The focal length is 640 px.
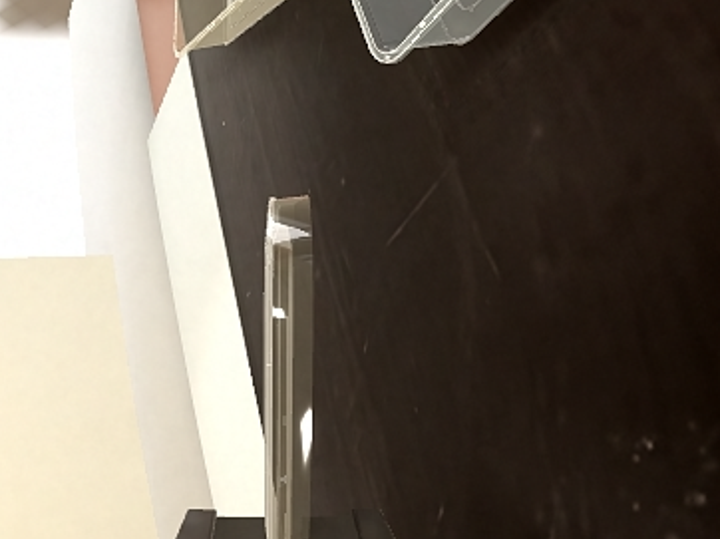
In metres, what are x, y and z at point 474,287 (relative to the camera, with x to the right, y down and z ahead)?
(0.055, 0.008, 0.306)

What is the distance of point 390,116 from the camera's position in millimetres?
362

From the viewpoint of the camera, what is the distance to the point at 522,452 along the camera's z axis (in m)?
0.275

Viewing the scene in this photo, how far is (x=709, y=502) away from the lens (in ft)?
0.648

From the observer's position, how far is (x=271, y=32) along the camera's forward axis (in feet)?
1.600

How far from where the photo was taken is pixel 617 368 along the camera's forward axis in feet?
0.778

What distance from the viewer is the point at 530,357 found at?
0.904 ft

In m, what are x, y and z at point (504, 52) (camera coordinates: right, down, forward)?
(0.069, -0.103, 0.289)

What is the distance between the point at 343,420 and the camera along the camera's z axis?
1.307ft

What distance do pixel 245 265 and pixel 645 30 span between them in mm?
373

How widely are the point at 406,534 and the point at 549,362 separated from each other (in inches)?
5.59

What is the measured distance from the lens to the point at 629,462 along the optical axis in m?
0.228

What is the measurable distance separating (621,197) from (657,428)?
0.289 feet

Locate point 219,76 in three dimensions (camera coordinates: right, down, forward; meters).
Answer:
(-0.125, -0.183, 0.576)

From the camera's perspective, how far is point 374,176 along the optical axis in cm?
37.5
